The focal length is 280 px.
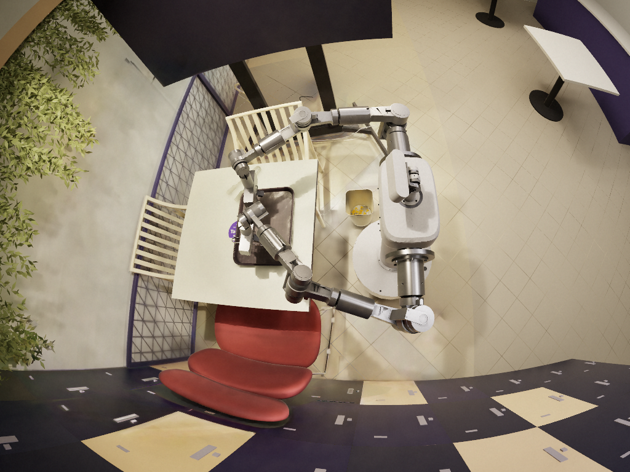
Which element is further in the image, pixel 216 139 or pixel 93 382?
pixel 216 139

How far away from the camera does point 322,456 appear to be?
668 millimetres

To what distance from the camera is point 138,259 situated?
1.509 m

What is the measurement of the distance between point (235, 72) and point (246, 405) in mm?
1914

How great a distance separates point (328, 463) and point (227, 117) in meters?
1.864

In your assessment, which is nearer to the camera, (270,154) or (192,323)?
(270,154)

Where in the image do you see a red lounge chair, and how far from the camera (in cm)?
(237,377), 120.5 cm

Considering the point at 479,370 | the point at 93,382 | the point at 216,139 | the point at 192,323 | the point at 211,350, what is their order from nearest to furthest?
the point at 93,382
the point at 211,350
the point at 479,370
the point at 192,323
the point at 216,139

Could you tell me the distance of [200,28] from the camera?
1035mm

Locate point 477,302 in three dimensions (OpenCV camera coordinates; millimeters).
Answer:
(1168, 477, 1723)

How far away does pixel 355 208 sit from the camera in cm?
209.4

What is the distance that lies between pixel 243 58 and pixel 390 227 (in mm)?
1205

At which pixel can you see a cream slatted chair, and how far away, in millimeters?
(277,124), 1691 millimeters

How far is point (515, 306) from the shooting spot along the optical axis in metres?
1.637

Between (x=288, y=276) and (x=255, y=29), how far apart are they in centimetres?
119.2

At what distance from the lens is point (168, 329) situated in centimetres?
177.5

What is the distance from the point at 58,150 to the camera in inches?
29.96

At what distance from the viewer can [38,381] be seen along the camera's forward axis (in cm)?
62.5

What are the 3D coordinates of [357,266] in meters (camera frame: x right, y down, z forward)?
(0.266, 0.190, 1.704)

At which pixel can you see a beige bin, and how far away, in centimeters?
(366, 193), 191.5 centimeters
